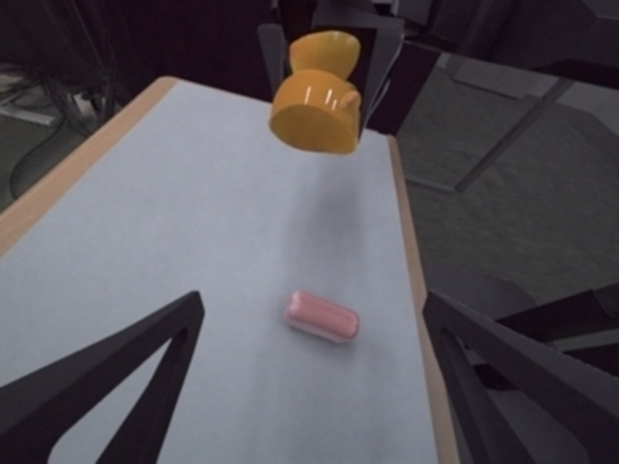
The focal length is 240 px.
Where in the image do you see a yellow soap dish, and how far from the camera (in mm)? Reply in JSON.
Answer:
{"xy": [306, 116], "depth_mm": 236}

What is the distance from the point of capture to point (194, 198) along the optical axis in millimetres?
361

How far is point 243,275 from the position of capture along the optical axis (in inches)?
12.11

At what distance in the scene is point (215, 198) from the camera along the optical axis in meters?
0.369

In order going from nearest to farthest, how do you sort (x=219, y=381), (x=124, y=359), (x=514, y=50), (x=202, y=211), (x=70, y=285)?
(x=124, y=359), (x=219, y=381), (x=70, y=285), (x=202, y=211), (x=514, y=50)

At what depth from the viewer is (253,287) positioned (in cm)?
30.2

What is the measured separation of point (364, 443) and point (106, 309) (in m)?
0.300

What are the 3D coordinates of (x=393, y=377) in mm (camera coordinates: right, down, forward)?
(97, 169, 275)

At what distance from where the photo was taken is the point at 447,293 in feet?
2.628

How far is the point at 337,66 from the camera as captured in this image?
0.522 ft

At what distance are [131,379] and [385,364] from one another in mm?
266

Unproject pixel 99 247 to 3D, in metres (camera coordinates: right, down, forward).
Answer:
(-0.257, 0.019, 0.290)

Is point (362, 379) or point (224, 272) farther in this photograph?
point (224, 272)

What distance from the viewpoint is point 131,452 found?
0.233 ft

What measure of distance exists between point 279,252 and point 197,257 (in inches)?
4.17

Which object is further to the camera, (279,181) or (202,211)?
(279,181)

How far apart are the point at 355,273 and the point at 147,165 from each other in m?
0.365

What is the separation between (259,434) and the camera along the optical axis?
223 millimetres
